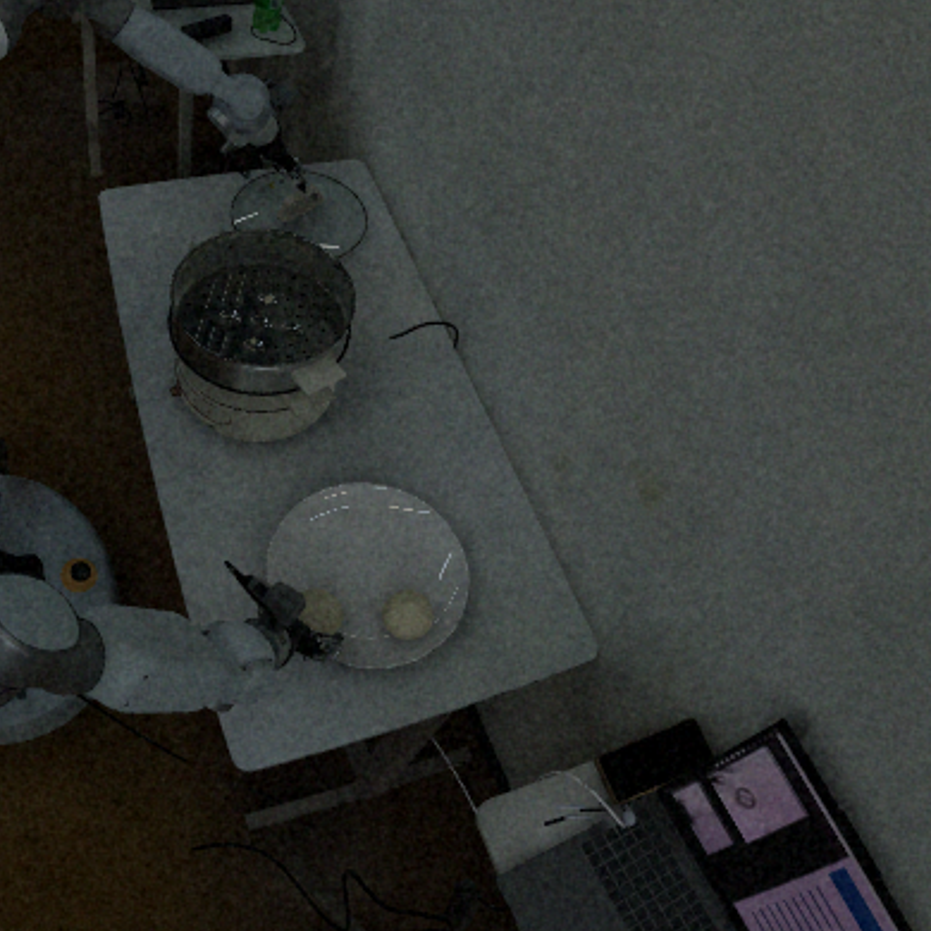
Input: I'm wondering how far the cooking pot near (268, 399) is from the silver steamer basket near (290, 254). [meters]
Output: Roughly 0.28 meters in a straight line.
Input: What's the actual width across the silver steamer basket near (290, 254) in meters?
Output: 0.30 meters
